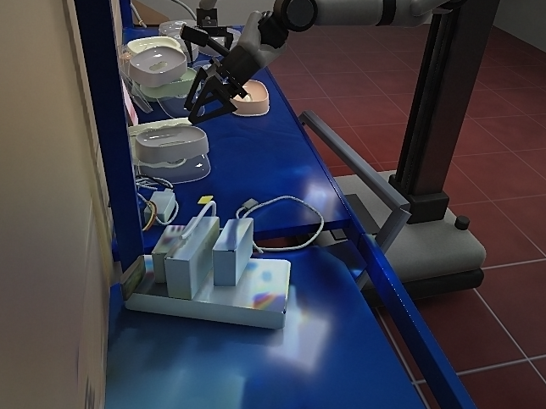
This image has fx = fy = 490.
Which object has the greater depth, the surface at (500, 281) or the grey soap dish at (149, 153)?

The surface at (500, 281)

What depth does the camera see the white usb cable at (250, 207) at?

84cm

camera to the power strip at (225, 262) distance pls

63cm

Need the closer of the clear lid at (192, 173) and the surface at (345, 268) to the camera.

The surface at (345, 268)

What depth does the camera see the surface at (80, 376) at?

43cm

